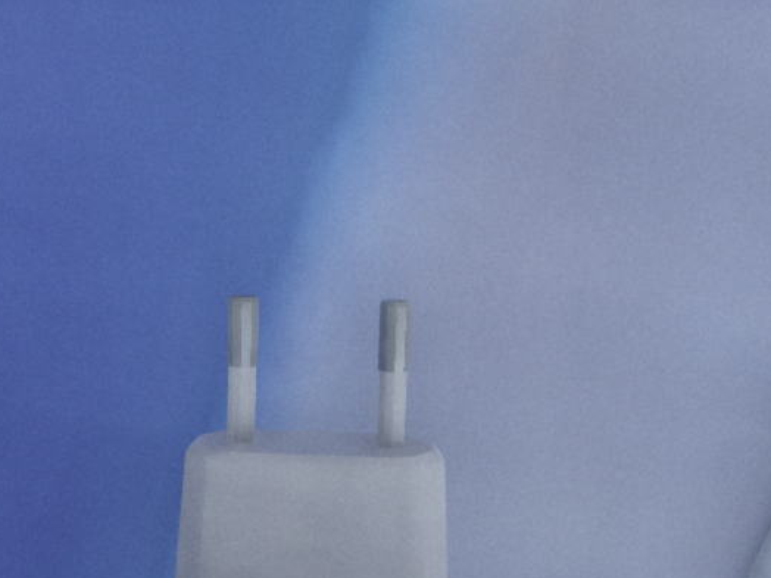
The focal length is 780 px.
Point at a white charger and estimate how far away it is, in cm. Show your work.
Pixel: (246, 530)
Opposite edges: (184, 464), (443, 464)
Size in the image = 443 − 184 = 259 px
Actual size ≈ 3.2 cm
Depth = focal length × actual size / size in the image = 780 × 3.2 / 259 = 9.6 cm
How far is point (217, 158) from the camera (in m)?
0.131
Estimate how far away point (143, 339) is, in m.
0.133
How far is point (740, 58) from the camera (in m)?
0.165
